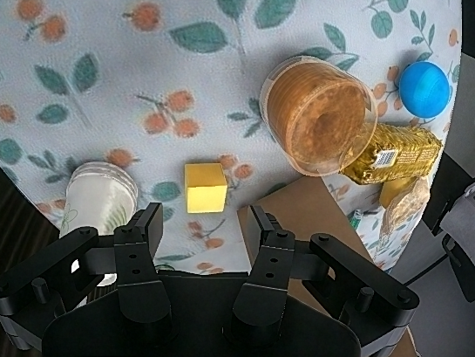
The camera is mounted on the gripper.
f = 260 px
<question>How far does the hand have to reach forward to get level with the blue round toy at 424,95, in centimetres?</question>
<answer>~5.0 cm</answer>
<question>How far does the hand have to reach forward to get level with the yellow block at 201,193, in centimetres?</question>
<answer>~7.9 cm</answer>
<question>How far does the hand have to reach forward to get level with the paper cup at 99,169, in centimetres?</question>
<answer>~8.1 cm</answer>
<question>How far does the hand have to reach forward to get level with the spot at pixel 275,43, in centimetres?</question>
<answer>~6.3 cm</answer>
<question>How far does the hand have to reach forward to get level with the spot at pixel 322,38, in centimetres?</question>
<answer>~6.7 cm</answer>
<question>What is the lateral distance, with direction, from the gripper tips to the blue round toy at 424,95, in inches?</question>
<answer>Right: 8.5 in</answer>
